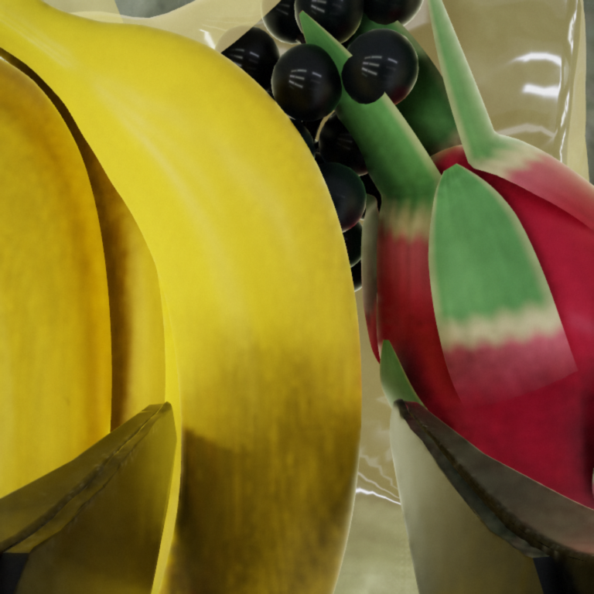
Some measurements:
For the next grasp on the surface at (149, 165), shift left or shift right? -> I'm going with left.
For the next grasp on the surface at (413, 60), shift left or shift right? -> I'm going with right.
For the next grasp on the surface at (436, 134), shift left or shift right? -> I'm going with right.
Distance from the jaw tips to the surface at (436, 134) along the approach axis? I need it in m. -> I'd say 0.082m.
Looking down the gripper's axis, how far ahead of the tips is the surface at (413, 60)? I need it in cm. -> 6.6cm along the approach axis.
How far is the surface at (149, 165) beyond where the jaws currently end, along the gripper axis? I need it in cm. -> 0.9cm in the pointing direction.
